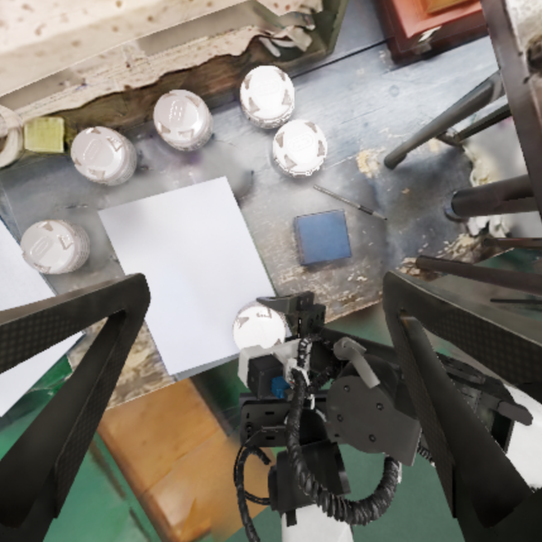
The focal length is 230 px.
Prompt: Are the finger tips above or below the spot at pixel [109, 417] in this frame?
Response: above

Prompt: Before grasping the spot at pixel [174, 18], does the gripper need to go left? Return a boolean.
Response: true

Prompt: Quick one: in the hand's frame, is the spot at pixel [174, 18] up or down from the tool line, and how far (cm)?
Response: up: 14.8 centimetres

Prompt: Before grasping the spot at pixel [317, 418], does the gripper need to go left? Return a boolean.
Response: false

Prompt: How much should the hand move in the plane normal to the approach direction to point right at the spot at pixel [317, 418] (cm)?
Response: right: 6.0 centimetres, down: 34.0 centimetres

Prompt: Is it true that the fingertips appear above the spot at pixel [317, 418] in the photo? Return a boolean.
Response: true

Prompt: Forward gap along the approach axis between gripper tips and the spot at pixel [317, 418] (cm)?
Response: 11.2 centimetres

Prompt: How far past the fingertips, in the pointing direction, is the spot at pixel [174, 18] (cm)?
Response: 23.9 centimetres

